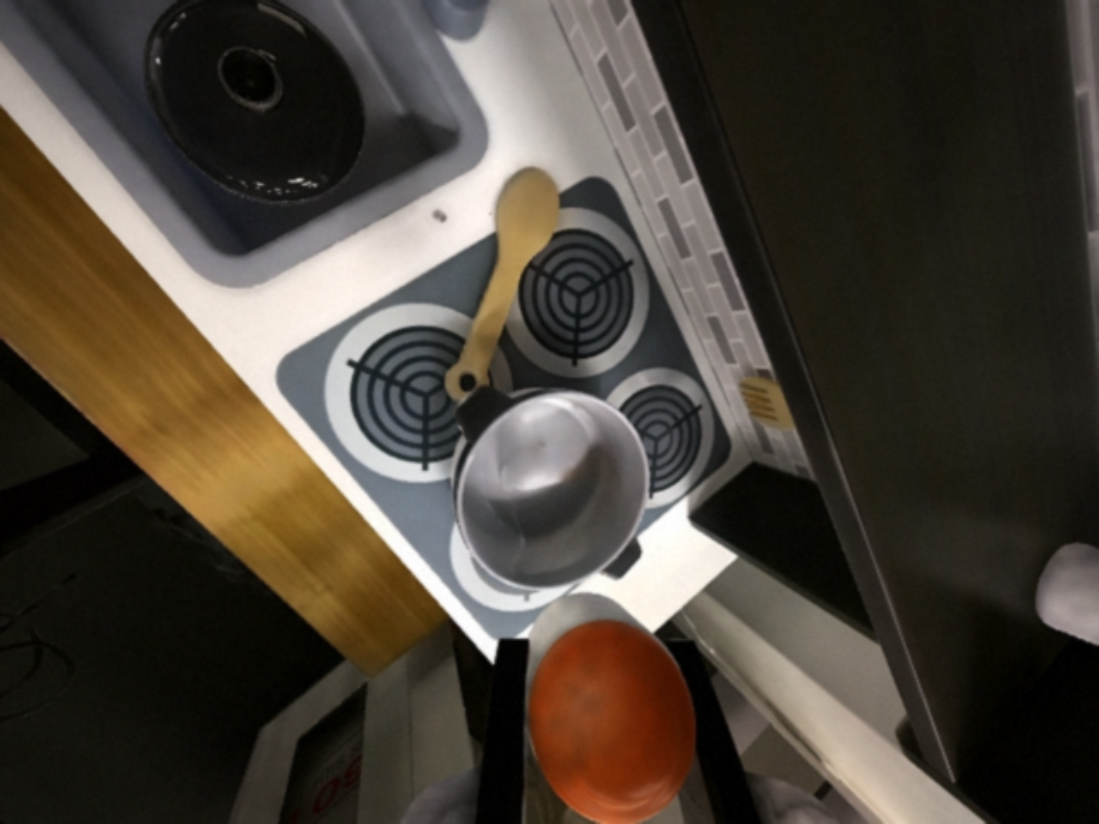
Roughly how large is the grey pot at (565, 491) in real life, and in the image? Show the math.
Physical size ≈ 12.6 cm
Edge pixels: (546, 590), (553, 388)
Size in pixels = √((553 - 546)² + (590 - 388)²) = 202 px
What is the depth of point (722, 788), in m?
0.065
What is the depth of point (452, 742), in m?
0.744
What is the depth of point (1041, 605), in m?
0.158
